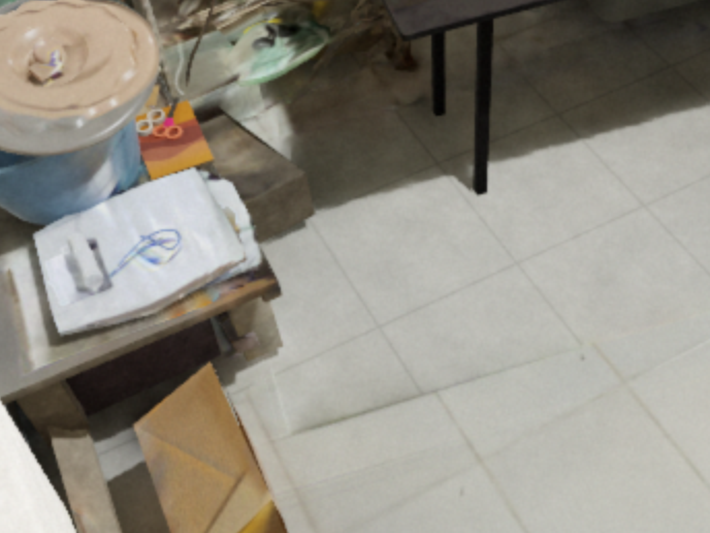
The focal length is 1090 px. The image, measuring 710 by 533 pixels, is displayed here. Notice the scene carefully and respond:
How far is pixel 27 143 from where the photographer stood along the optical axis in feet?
6.732

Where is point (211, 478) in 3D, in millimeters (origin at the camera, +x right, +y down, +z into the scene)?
(-275, 404, 2129)

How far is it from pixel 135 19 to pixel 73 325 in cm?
64.1

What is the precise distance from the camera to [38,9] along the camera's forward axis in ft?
7.350

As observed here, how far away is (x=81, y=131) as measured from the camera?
6.797 ft

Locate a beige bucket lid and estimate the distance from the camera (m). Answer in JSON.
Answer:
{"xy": [21, 116], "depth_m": 2.071}

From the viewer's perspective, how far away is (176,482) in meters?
2.170

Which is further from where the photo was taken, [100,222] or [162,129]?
[162,129]

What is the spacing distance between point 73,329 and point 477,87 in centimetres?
111.4

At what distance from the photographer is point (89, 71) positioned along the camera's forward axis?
2140mm

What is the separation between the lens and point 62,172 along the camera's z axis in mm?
2207

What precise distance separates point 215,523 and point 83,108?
0.825 meters

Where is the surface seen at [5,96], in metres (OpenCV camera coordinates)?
(-0.676, -0.329, 2.097)

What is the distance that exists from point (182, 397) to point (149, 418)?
84 millimetres

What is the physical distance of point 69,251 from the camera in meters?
2.290

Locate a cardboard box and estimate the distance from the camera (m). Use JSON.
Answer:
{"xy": [192, 461], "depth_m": 2.167}

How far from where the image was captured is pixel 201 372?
2.258m

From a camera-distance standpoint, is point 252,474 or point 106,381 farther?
point 106,381
